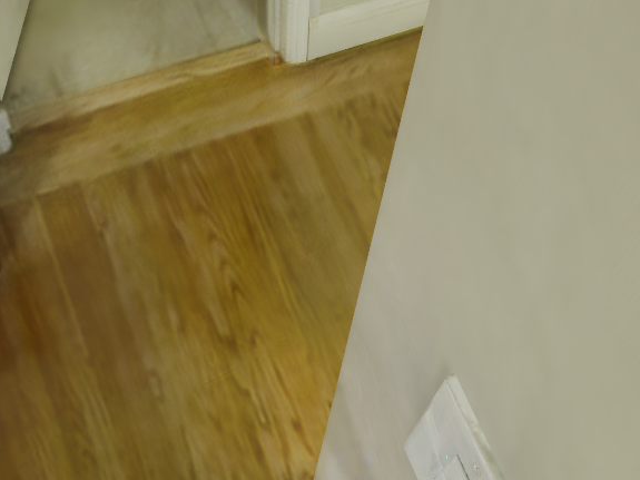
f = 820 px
**Estimate the true distance between pixel x=405, y=27 and pixel x=16, y=199. Answer in feet. Number only.**
3.6

**dist pixel x=8, y=170 to pixel x=230, y=3, in feet? Number only.**
2.4

**Pick the farther one: pixel x=230, y=3 or pixel x=278, y=265.**
pixel x=230, y=3

